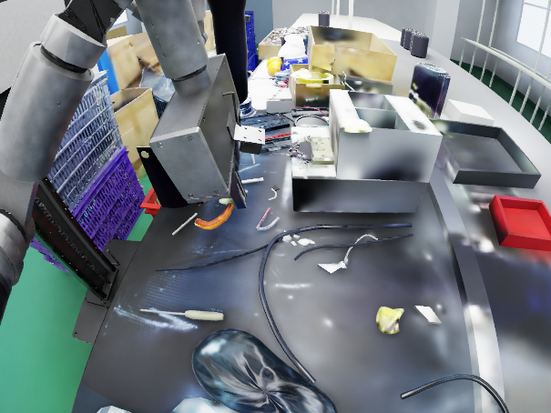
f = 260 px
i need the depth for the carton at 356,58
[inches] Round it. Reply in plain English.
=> The carton at 356,58 has a depth from the camera of 25 inches.
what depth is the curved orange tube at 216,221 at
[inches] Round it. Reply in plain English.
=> Measured from the camera, the curved orange tube at 216,221 is 13 inches away.
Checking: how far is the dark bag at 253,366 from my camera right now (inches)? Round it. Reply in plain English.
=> The camera sees the dark bag at 253,366 at a depth of 10 inches.
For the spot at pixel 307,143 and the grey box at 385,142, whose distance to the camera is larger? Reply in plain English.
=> From the camera's viewpoint, the farther of the spot at pixel 307,143 and the grey box at 385,142 is the spot at pixel 307,143.
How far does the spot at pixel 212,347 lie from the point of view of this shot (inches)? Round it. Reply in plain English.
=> The spot at pixel 212,347 has a depth from the camera of 10 inches.
